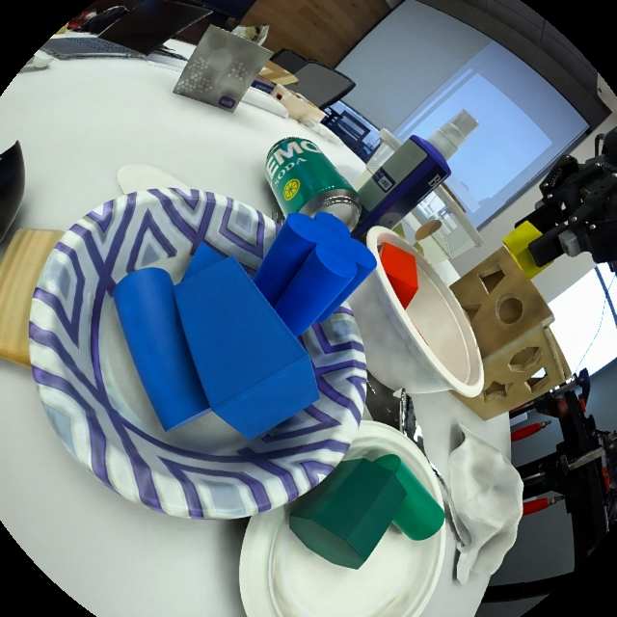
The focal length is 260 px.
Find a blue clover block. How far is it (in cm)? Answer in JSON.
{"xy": [320, 254], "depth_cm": 8.9}
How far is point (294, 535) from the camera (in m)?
0.086
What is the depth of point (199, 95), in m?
0.292
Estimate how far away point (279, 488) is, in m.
0.066
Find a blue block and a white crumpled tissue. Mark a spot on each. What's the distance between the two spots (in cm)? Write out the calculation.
Blue block: at (248, 359), depth ≈ 6.7 cm
White crumpled tissue: at (489, 503), depth ≈ 15.1 cm
Gap across the image ≈ 25.4 cm
Depth gap = 15.1 - 6.7 = 8.4 cm
Total distance = sqrt(gap across the image^2 + depth gap^2) = sqrt(25.4^2 + 8.4^2) = 26.8 cm
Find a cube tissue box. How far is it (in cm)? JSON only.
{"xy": [207, 83], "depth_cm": 27.8}
